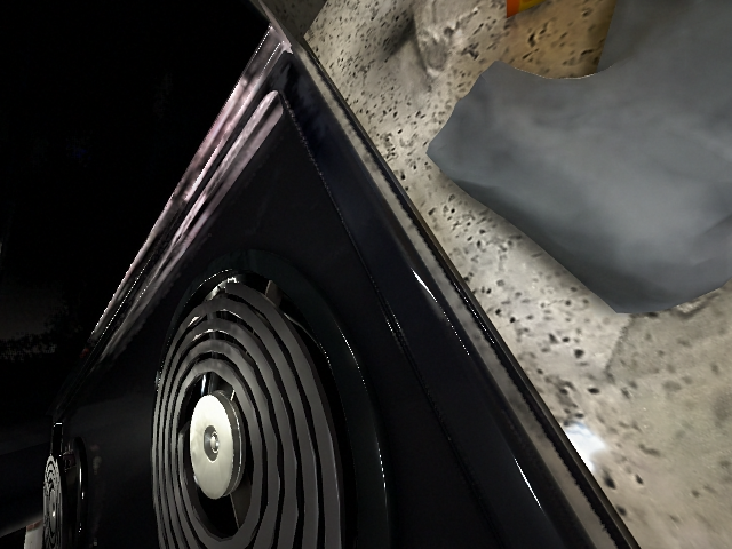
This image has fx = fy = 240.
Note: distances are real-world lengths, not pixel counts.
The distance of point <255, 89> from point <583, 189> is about 18.8 cm.
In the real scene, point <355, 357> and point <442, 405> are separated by 3.9 cm, point to point.
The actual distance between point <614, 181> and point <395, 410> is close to 10.9 cm.
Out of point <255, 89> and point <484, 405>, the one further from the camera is point <255, 89>.
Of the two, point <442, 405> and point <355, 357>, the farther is point <355, 357>.
